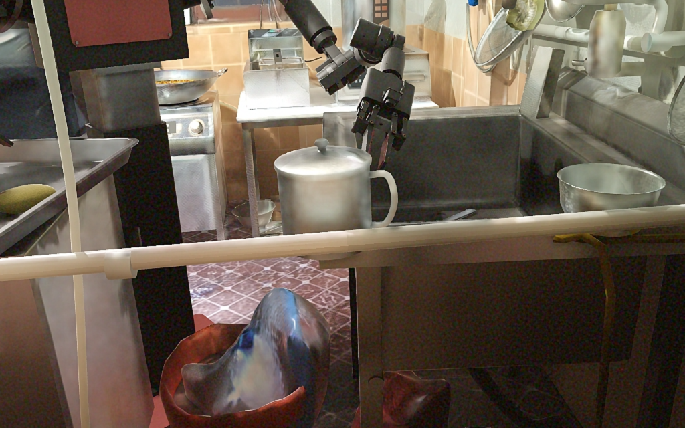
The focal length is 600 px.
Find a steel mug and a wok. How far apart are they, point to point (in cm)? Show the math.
Steel mug: pixel (336, 197), depth ≈ 73.3 cm
Wok: pixel (192, 89), depth ≈ 251.4 cm
Gap in the image plane ≈ 79.7 cm
Depth gap = 251.4 - 73.3 = 178.1 cm
Distance = √(gap in the image plane² + depth gap²) = √(79.7² + 178.1²) = 195.1 cm
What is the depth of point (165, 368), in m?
1.235
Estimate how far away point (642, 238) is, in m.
0.760
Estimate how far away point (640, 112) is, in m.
1.086
